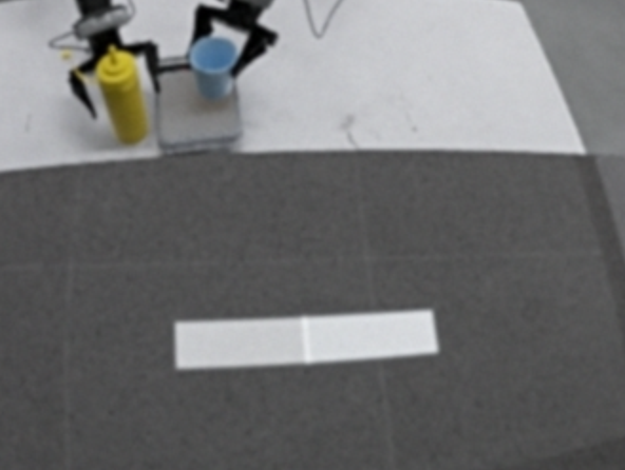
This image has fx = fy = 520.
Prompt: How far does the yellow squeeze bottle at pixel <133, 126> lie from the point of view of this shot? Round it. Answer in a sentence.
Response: The camera is 0.78 m from the yellow squeeze bottle at pixel <133, 126>.

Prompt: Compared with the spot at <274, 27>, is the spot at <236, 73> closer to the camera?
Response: Yes

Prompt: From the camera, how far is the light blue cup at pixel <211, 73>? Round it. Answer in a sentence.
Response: It's 0.73 m away.

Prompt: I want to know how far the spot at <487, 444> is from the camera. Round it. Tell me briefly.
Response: Close to 0.61 m.

